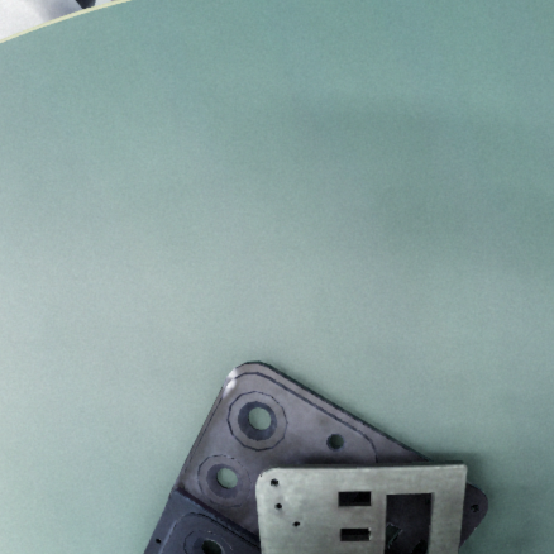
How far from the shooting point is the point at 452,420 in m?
0.103

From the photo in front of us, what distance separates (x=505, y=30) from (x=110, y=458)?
0.161m

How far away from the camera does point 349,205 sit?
110mm

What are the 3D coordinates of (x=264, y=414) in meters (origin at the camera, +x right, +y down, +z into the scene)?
(-0.003, 0.034, 0.115)

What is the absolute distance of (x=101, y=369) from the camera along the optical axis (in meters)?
0.127

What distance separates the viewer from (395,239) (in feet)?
0.352

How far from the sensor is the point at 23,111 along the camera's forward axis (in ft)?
0.446

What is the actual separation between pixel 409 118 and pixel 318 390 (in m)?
0.070

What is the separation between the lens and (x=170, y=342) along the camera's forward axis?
0.398 feet

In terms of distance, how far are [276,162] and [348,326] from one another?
4.4cm

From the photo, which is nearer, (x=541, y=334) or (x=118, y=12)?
(x=541, y=334)

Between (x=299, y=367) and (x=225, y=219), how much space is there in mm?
41

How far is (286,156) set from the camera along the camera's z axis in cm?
11.4

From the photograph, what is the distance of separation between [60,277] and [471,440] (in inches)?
4.82

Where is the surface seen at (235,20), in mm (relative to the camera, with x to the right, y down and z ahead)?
(-13, -71, 118)

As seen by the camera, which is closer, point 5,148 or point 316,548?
point 316,548

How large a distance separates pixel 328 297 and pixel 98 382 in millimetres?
71

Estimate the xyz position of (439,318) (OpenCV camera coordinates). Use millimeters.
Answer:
(38, 9, 104)

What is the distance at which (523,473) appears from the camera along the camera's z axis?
0.322 feet

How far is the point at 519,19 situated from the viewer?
9.9 cm
